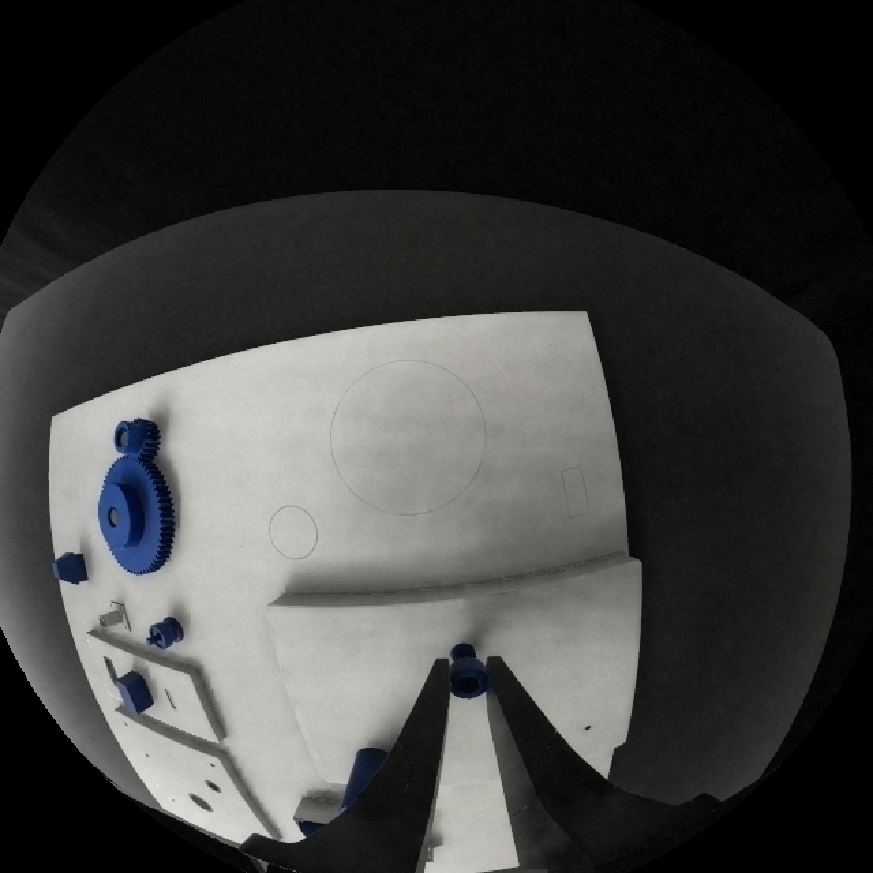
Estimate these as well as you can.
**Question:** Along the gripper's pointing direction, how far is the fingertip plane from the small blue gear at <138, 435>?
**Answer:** Approximately 45 millimetres

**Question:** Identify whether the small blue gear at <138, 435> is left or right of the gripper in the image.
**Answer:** Left

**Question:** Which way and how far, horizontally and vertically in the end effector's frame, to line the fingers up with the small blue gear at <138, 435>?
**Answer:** 154 millimetres left / 64 millimetres up

